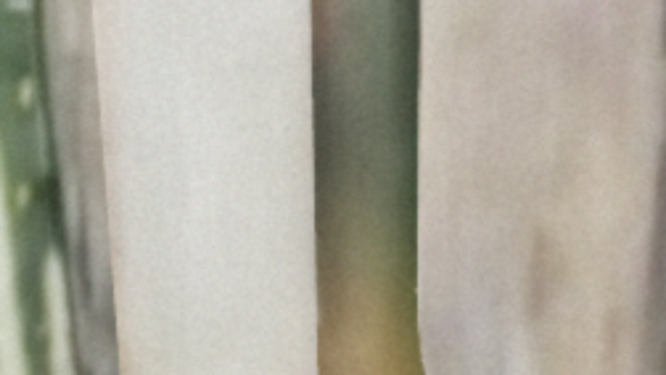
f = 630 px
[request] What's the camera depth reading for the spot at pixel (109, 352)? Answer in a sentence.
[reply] It's 5.5 inches away.
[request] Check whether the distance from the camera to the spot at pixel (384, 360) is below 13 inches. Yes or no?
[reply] Yes
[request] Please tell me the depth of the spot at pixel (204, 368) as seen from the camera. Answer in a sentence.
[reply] I'd estimate 5.1 inches.
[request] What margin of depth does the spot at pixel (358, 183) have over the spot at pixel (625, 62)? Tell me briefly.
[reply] 0.8 inches, approximately.
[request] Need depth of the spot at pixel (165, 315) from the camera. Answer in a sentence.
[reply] It's about 5.0 inches away.
